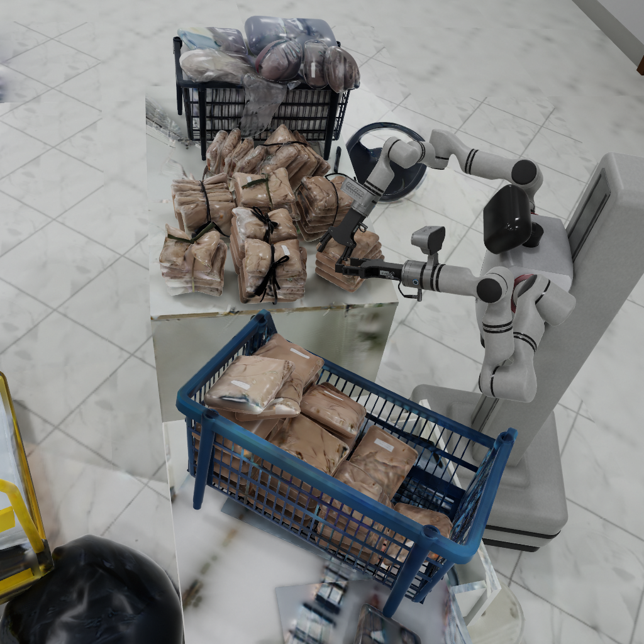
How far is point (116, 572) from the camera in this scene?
2.053 metres

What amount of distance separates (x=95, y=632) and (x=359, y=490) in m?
1.091

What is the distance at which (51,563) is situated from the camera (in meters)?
2.060

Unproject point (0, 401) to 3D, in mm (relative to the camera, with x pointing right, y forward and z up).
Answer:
(-1109, 2352, -275)

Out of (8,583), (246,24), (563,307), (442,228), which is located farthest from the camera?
(246,24)

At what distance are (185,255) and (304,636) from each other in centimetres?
99.6

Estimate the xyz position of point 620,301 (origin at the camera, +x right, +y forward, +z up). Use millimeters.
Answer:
(748, 1707, 51)

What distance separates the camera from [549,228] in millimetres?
1757

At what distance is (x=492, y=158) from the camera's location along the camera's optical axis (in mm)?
1860

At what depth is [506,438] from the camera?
128.5cm

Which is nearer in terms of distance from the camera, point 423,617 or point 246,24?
point 423,617

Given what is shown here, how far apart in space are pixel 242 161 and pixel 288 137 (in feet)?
0.563

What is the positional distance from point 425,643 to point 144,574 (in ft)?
3.803

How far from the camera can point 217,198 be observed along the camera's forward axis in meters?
1.976

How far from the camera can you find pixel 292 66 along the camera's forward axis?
6.881 feet

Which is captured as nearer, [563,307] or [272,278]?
[563,307]

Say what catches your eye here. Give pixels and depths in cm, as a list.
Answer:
- blue crate [480,503]: 115.5 cm
- plastic-wrapped package [195,34]: 216.1 cm
- clear plastic bag [200,63]: 207.4 cm

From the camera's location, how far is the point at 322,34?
86.07 inches
